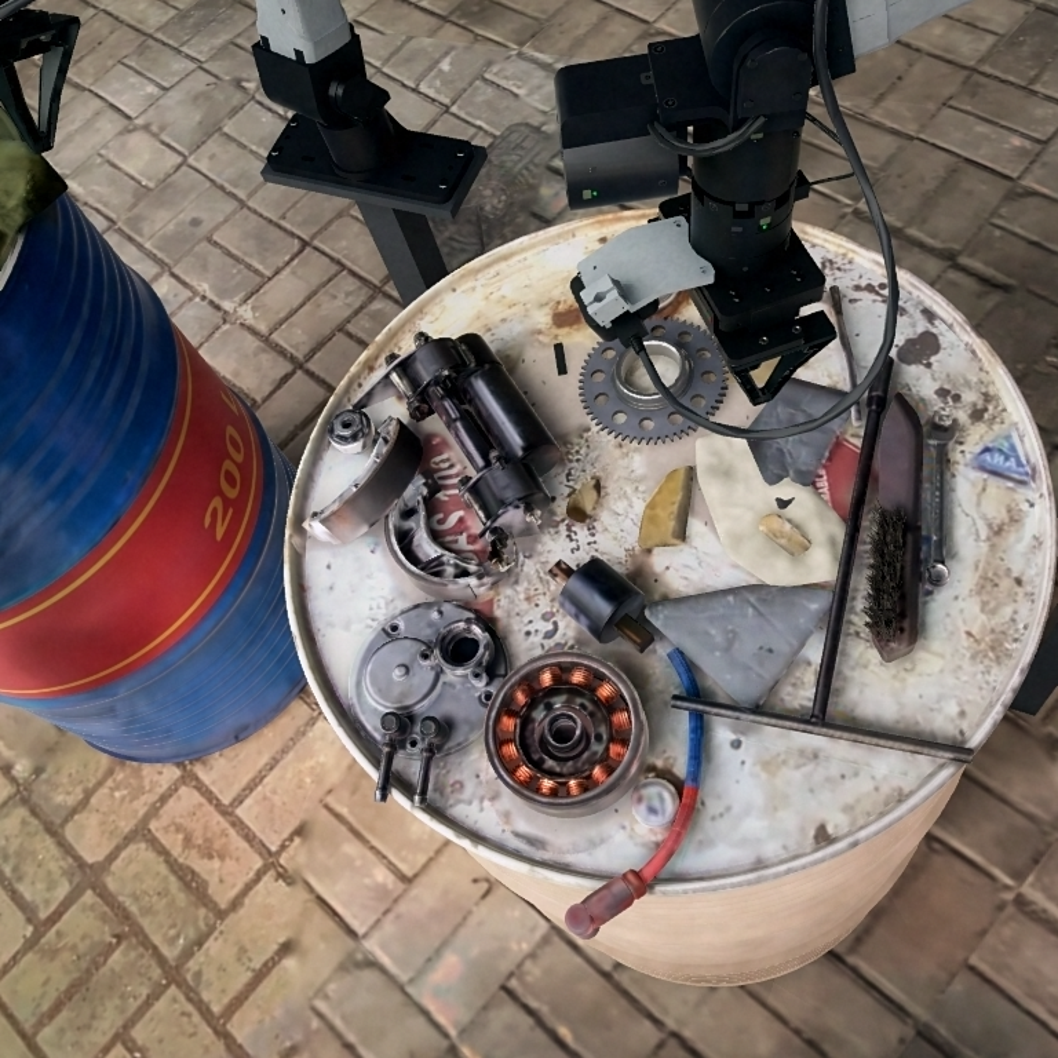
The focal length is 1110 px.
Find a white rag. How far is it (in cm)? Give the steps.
Pixel: (734, 469)
Edges: (732, 559), (788, 476)
Apparent size = sqrt((788 - 732)^2 + (559 - 476)^2) = 100 px
Physical size ≈ 7.6 cm
Distance from the camera = focal length * physical size / apparent size = 1110 * 7.6 / 100 = 84.4 cm
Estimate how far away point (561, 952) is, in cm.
152.3
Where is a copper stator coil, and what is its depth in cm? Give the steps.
Pixel: (547, 748)
Edges: (508, 674), (626, 792)
Apparent size = sqrt((626 - 508)^2 + (792 - 674)^2) = 167 px
Physical size ≈ 11.2 cm
Distance from the camera = focal length * physical size / apparent size = 1110 * 11.2 / 167 = 74.4 cm
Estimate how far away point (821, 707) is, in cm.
72.5
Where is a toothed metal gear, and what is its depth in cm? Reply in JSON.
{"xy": [637, 413], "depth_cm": 86.9}
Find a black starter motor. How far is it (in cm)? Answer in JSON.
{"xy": [418, 372], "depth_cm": 87.1}
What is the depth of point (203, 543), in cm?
145.0
